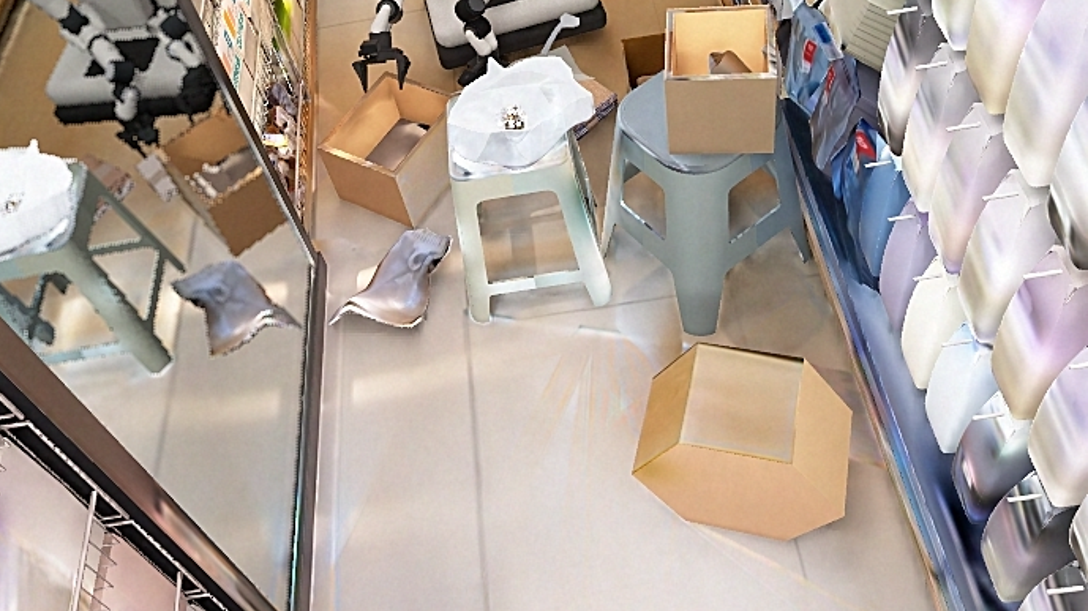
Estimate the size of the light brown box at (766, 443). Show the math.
Real span: about 37.1 cm
Opposite edges: (642, 419), (847, 460)
Span in pixels = sqrt((847 - 642)^2 + (460 - 419)^2) = 209 px
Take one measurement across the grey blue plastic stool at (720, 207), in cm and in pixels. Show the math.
Real span: about 42.9 cm
Opposite edges: (606, 194), (803, 217)
Span in pixels = sqrt((803 - 606)^2 + (217 - 194)^2) = 198 px
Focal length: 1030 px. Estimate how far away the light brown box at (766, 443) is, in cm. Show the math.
Distance from the camera = focal length * real span / span in pixels = 1030 * 37.1 / 209 = 182.8 cm
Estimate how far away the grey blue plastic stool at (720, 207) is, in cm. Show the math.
Distance from the camera = focal length * real span / span in pixels = 1030 * 42.9 / 198 = 223.2 cm
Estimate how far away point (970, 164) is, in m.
1.44
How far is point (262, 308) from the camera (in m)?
2.09
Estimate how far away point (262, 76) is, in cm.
244.4
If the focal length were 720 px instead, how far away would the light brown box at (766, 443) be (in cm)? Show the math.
Distance from the camera = focal length * real span / span in pixels = 720 * 37.1 / 209 = 127.8 cm
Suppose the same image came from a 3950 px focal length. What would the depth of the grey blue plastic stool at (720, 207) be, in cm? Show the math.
Distance from the camera = focal length * real span / span in pixels = 3950 * 42.9 / 198 = 855.8 cm
